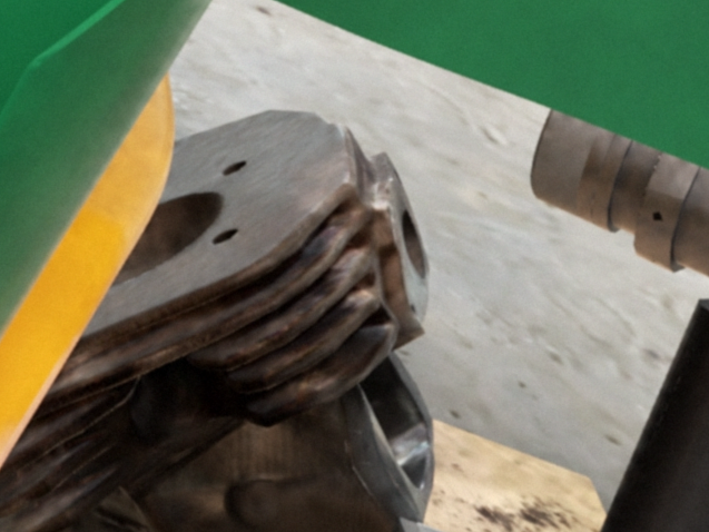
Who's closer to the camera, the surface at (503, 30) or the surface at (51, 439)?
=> The surface at (503, 30) is the nearer one.
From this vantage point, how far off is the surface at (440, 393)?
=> It's roughly 196 cm from the lens.
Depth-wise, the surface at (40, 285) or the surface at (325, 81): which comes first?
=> The surface at (40, 285), I think.
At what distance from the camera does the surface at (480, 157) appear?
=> It's roughly 226 cm from the lens.
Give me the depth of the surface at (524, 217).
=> Somewhere near 221 cm.
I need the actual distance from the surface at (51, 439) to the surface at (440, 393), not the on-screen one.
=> Close to 41 cm.
